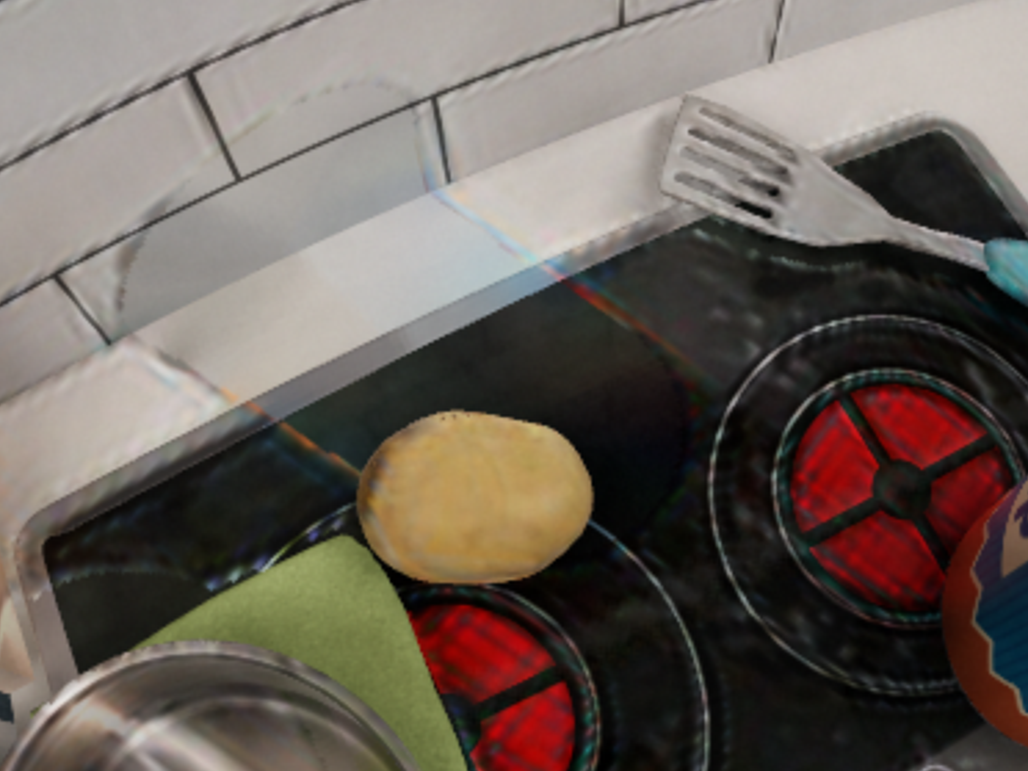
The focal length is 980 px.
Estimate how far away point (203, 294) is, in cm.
24.2
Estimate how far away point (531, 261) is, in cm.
24.4
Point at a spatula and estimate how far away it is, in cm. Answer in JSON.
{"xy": [1018, 272], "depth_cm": 22.5}
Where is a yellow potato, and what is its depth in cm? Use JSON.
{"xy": [526, 501], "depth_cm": 19.1}
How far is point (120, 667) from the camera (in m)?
0.174
